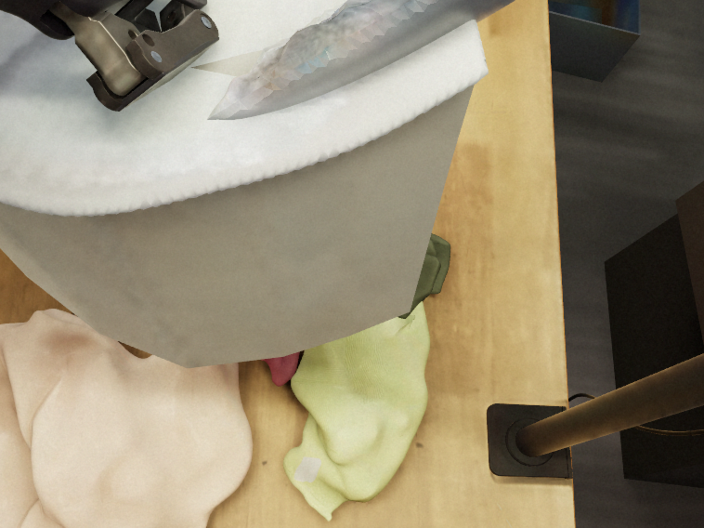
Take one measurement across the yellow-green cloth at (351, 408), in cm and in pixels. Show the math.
Actual size ≈ 11.1 cm
Endpoints: (302, 404), (423, 415)
Size in the image = √((423 - 302)² + (415 - 404)²) = 121 px
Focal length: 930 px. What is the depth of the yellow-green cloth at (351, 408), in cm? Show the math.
Depth = focal length · actual size / size in the image = 930 · 11.1 / 121 = 85.3 cm
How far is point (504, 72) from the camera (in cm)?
101.6
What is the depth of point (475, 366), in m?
0.906
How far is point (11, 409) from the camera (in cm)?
78.2
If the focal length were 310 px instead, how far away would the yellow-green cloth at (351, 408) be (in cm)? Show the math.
Depth = focal length · actual size / size in the image = 310 · 11.1 / 121 = 28.4 cm
